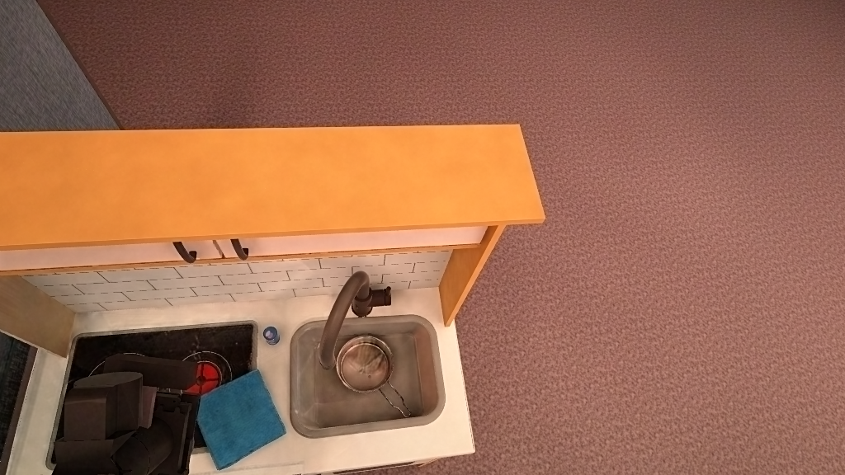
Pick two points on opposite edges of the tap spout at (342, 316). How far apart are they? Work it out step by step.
True size ≈ 14.4 cm
Edge pixels: (320, 364), (364, 271)
Size in pixels = √((364 − 320)² + (364 − 271)²) = 103 px
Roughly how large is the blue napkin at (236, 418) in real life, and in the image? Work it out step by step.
True size ≈ 11.1 cm
Edge pixels: (222, 385), (252, 452)
Size in pixels = √((252 − 222)² + (452 − 385)²) = 73 px
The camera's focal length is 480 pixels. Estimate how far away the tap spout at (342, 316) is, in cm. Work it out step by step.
Distance = focal length × true size / size in pixels = 480 × 14.4 / 103 = 67.1 cm
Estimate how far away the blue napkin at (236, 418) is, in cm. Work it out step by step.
Distance = focal length × true size / size in pixels = 480 × 11.1 / 73 = 73.0 cm
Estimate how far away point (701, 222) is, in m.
1.817
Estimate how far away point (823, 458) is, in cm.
144.9
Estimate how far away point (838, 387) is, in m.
1.565
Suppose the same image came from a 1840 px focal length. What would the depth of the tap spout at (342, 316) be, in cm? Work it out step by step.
Distance = focal length × true size / size in pixels = 1840 × 14.4 / 103 = 257.2 cm
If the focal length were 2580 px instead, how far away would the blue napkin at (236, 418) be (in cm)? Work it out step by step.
Distance = focal length × true size / size in pixels = 2580 × 11.1 / 73 = 392.3 cm
